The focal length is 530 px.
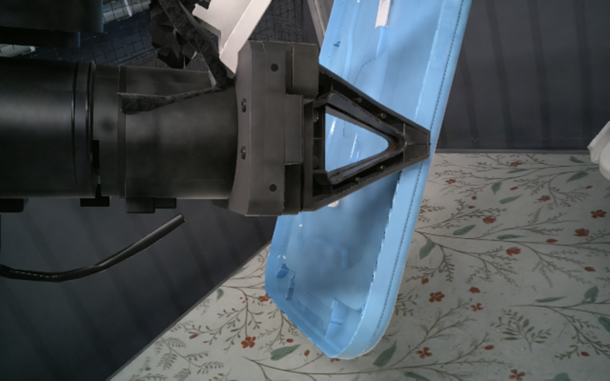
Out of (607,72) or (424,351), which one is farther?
(607,72)

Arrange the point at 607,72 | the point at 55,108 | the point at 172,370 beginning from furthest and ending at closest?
the point at 607,72, the point at 172,370, the point at 55,108

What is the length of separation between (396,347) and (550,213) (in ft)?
0.863

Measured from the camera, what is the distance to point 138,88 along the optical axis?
20.9cm

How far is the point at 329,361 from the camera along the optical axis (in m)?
0.522

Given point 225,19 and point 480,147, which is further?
point 480,147

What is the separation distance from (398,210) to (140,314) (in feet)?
1.742

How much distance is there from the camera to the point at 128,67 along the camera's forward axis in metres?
0.219

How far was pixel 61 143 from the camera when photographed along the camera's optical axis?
19.7cm

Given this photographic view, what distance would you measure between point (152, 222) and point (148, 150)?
51.9 centimetres

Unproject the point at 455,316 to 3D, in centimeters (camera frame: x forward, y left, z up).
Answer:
(52.4, -14.8, -12.5)

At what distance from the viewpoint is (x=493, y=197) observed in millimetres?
697

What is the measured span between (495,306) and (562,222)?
15.7 centimetres

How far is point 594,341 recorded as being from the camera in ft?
1.468

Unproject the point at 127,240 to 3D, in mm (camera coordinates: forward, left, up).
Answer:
(678, 227, -64)

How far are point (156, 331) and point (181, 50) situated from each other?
1.882 ft

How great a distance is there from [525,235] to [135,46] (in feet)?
1.714

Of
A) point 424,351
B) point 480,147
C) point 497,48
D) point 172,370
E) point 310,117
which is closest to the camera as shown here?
point 310,117

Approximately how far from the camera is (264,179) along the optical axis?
19.6 centimetres

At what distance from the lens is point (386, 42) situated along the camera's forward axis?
0.383 m

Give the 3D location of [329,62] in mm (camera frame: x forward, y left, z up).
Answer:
(513, -23, 124)

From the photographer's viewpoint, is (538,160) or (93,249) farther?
(538,160)

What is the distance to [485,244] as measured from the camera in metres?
0.613
